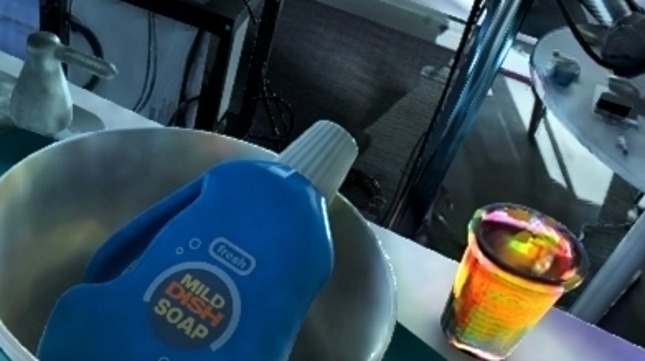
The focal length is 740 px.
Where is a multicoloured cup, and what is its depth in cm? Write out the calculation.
Pixel: (502, 281)
Opposite edges: (443, 331), (555, 220)
Apparent span = √((555 - 443)² + (331 - 220)²) = 158 px
True span ≈ 6.9 cm
Distance from the camera = focal length × true span / apparent span = 740 × 6.9 / 158 = 32.3 cm
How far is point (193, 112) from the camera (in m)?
1.77
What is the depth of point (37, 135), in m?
0.25
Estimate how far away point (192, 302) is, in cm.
21.0
